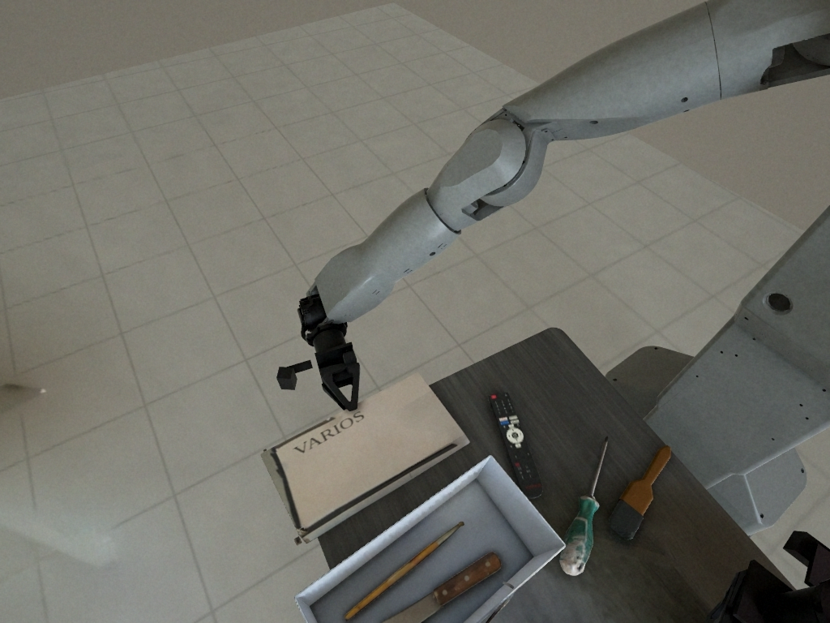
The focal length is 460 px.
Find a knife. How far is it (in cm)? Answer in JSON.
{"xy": [449, 592], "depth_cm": 61.1}
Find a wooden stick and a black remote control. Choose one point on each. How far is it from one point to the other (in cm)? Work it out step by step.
Wooden stick: pixel (429, 550), depth ≈ 64.4 cm
Black remote control: pixel (533, 490), depth ≈ 69.7 cm
Difference in the image plane ≈ 17.1 cm
Depth difference = 69.7 − 64.4 = 5.3 cm
Straight-line distance = √(difference in the image plane² + depth difference²) = √(17.1² + 5.3²) = 17.9 cm
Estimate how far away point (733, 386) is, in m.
0.739
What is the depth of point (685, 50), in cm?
52.7
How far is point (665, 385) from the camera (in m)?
1.171
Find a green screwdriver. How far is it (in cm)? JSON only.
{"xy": [571, 553], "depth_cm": 62.9}
